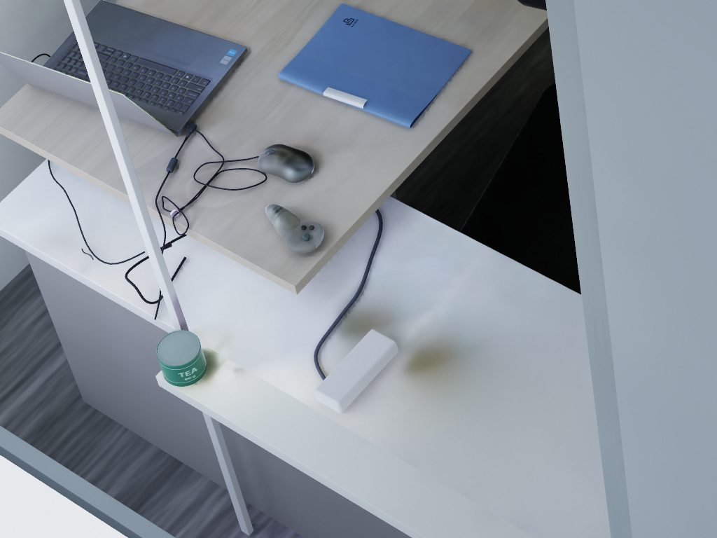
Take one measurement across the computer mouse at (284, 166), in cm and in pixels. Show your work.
Real size ≈ 6.3 cm
Endpoints: (280, 177), (292, 147)
Size in pixels = sqrt((292 - 280)^2 + (177 - 147)^2) = 32 px
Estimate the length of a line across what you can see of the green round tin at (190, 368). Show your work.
Real size ≈ 8.1 cm
Endpoints: (164, 377), (206, 363)
Size in pixels = sqrt((206 - 164)^2 + (377 - 363)^2) = 44 px
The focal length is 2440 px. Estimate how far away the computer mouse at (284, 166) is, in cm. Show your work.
Distance from the camera = focal length * real size / size in pixels = 2440 * 6.3 / 32 = 480.4 cm
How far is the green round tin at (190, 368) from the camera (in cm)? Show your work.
Distance from the camera = focal length * real size / size in pixels = 2440 * 8.1 / 44 = 449.2 cm
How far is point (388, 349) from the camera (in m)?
4.389
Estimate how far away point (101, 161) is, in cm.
471.5
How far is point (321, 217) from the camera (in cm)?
454.1
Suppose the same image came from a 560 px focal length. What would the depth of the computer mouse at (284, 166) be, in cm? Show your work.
Distance from the camera = focal length * real size / size in pixels = 560 * 6.3 / 32 = 110.2 cm
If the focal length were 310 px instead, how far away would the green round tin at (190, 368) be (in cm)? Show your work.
Distance from the camera = focal length * real size / size in pixels = 310 * 8.1 / 44 = 57.1 cm
